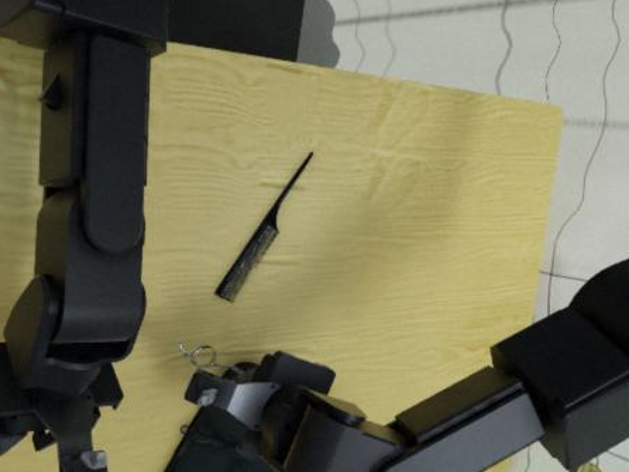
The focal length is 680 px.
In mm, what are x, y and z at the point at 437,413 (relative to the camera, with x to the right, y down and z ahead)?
(104, 150, 567)

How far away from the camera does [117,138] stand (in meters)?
0.48

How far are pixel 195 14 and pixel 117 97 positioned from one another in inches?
31.33

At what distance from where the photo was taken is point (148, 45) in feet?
1.67

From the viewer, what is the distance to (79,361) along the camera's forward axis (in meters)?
0.49

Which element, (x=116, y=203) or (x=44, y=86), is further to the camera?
(x=44, y=86)

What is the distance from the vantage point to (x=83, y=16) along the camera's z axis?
46.0cm

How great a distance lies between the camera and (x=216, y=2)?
1.23 m

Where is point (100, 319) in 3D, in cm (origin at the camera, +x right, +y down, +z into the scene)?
(-14.9, 5.8, 47.7)

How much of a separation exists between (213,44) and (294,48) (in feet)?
0.55

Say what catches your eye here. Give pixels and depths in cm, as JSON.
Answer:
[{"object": "black tail comb", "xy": [263, 233], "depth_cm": 78.1}]

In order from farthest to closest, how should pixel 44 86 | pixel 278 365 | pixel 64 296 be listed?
1. pixel 278 365
2. pixel 44 86
3. pixel 64 296

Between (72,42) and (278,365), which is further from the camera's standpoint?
(278,365)

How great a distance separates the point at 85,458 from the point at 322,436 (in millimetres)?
179

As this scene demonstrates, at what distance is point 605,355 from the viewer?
1.806ft

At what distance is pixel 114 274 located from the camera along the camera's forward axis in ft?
1.59

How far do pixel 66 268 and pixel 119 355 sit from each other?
0.09 m

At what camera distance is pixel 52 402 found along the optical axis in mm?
511
